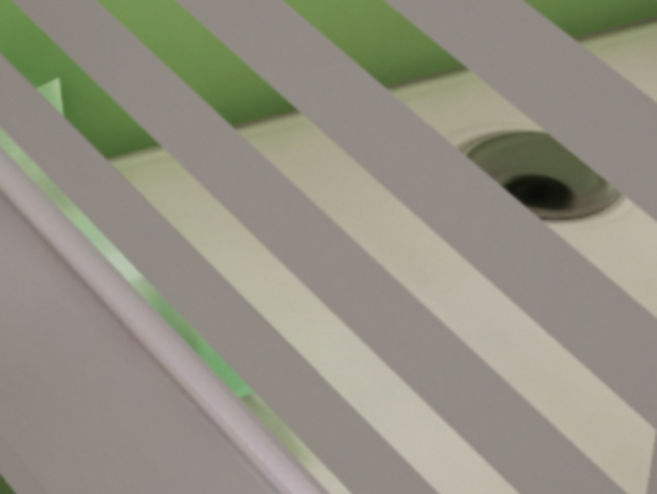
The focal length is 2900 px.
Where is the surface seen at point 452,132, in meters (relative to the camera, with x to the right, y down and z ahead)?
(0.050, -0.046, 1.174)

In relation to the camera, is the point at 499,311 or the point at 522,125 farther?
the point at 522,125

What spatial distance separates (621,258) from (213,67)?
0.18 m

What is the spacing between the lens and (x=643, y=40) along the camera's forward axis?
4.097ft

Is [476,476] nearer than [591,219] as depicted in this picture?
Yes

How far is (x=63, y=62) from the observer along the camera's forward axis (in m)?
1.11

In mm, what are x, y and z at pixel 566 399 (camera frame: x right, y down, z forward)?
(84, 54, 1025)

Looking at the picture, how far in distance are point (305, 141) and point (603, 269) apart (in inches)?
5.52

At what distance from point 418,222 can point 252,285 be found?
8.0 centimetres

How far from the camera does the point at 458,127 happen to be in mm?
1178

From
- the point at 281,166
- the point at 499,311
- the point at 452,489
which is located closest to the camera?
the point at 452,489

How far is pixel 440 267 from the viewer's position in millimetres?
1090

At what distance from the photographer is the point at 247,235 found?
3.612 ft

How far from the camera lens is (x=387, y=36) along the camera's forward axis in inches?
46.82

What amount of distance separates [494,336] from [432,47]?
191 mm

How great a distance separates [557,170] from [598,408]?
0.512 ft

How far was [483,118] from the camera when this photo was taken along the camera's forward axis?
118.5 centimetres

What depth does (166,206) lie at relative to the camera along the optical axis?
3.656 feet

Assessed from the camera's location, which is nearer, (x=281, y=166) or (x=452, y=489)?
(x=452, y=489)

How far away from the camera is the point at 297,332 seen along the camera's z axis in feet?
3.44

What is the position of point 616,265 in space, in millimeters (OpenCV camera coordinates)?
(109, 7, 1099)

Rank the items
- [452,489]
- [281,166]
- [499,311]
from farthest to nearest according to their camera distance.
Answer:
[281,166], [499,311], [452,489]

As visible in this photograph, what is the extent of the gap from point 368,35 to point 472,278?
143mm
